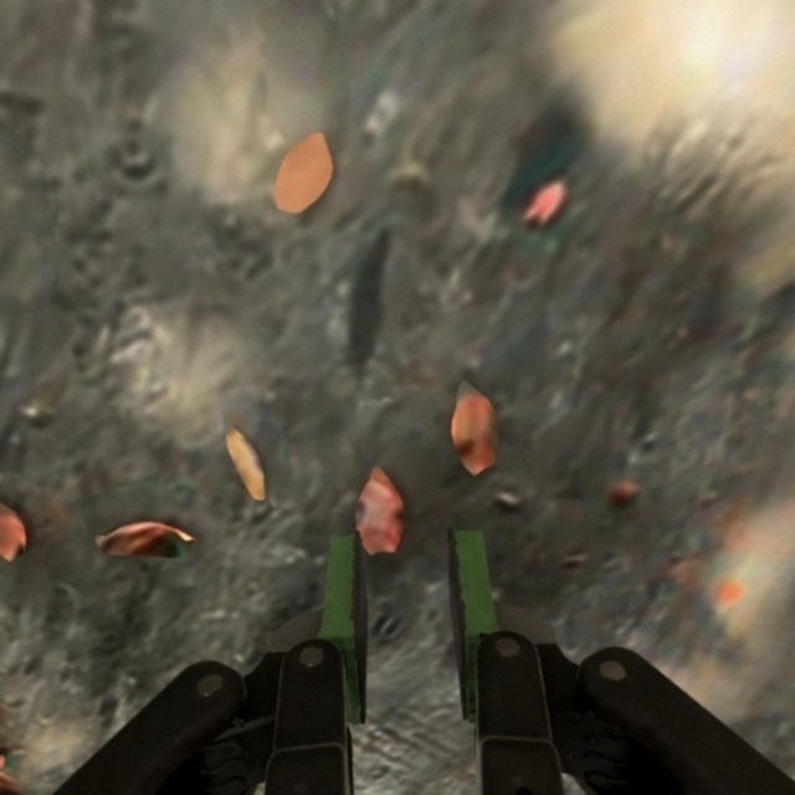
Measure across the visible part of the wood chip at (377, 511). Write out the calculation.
Actual size ≈ 1.3 cm
Opposite edges: (356, 511), (403, 511)
Size in pixels = 403 - 356 = 47 px
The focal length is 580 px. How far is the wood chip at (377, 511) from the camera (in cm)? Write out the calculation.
Depth = focal length · actual size / size in pixels = 580 · 1.3 / 47 = 16.0 cm
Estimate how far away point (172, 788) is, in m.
0.106
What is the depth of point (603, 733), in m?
0.102
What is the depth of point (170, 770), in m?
0.095
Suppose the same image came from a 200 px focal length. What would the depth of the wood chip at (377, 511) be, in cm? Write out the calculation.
Depth = focal length · actual size / size in pixels = 200 · 1.3 / 47 = 5.5 cm
